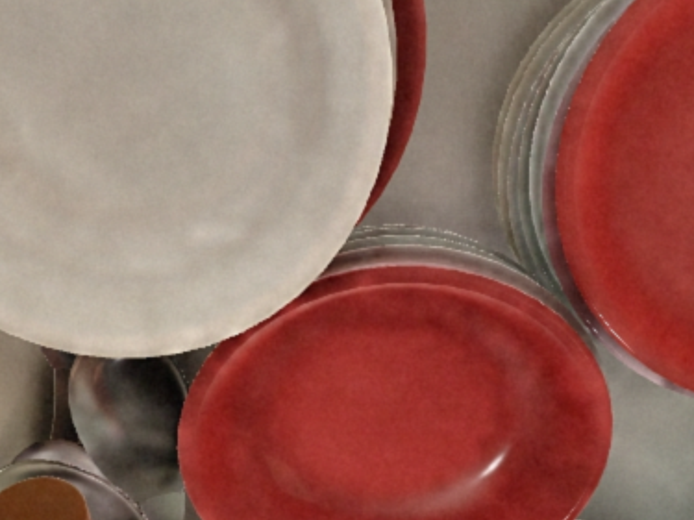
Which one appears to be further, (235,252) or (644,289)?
(644,289)

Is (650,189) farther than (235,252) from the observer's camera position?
Yes

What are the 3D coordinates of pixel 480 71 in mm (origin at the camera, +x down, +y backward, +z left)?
(-47, -220, -33)

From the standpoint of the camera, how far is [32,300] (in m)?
0.152

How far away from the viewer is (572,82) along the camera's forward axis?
0.170 m

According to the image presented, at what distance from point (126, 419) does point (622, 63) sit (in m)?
0.156

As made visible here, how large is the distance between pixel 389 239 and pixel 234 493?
0.228 ft

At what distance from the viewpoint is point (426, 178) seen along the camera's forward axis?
22.8 centimetres

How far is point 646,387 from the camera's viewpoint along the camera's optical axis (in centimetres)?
24.4

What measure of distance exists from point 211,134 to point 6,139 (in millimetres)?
38

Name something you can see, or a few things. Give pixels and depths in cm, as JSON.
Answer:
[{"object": "red sauce dish", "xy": [469, 480], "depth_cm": 20.8}]

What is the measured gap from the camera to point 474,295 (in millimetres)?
170

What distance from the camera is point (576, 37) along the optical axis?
0.569 ft

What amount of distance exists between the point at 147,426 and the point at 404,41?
0.446ft

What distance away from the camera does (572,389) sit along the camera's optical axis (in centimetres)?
18.4

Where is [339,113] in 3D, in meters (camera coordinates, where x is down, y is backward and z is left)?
(-0.024, -0.144, 0.001)

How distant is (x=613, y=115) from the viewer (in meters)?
0.175
